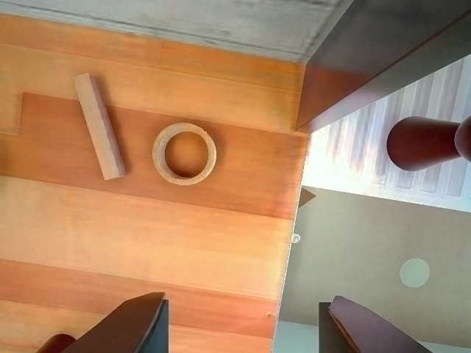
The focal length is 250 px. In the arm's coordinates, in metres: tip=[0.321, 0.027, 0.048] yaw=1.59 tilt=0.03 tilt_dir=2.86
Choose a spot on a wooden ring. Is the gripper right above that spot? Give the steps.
Wooden ring: at (160, 162)
Spot straight below the gripper: (237, 225)
Offset right in the picture ≈ -0.050 m
Offset up in the picture ≈ 0.046 m
Picture right, in the arm's axes = (cos(yaw), sin(yaw)) = (cos(1.59), sin(1.59)) = (-0.019, 1.000)
Picture up, in the arm's axes = (-sin(yaw), cos(yaw)) = (-1.000, -0.019)
Move = offset right * picture right + offset up * picture up = -0.050 * (-0.019, 1.000) + 0.046 * (-1.000, -0.019) = (-0.045, -0.051) m
New position = tip + move = (0.321, 0.027) + (-0.045, -0.051) = (0.276, -0.024) m
Distance to move = sqrt((-0.045)^2 + (-0.051)^2) = 0.068 m
Lined up (within 0.02 m)? 0.068 >= 0.02, so no
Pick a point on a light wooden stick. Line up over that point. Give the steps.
Light wooden stick: at (82, 84)
Spot straight below the gripper: (237, 225)
Offset right in the picture ≈ -0.099 m
Offset up in the picture ≈ 0.096 m
Picture right, in the arm's axes = (cos(yaw), sin(yaw)) = (cos(1.59), sin(1.59)) = (-0.019, 1.000)
Picture up, in the arm's axes = (-sin(yaw), cos(yaw)) = (-1.000, -0.019)
Move = offset right * picture right + offset up * picture up = -0.099 * (-0.019, 1.000) + 0.096 * (-1.000, -0.019) = (-0.094, -0.101) m
New position = tip + move = (0.321, 0.027) + (-0.094, -0.101) = (0.227, -0.074) m
Distance to move = sqrt((-0.094)^2 + (-0.101)^2) = 0.138 m
Lined up already (within 0.02 m)? 0.138 >= 0.02, so no
